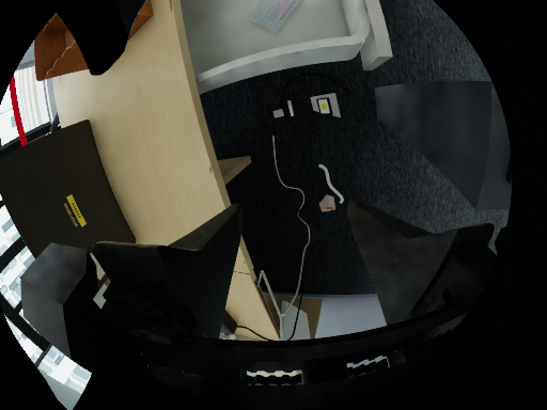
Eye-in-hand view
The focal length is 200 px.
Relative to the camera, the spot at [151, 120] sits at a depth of 9.1 inches.
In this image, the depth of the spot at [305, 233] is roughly 46.1 inches.
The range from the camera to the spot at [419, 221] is 35.2 inches.
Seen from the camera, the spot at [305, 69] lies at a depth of 28.1 inches.
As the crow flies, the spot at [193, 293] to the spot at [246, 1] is 15.7 inches.
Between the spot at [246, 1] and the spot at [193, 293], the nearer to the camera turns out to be the spot at [193, 293].
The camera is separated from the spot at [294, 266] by 53.3 inches.
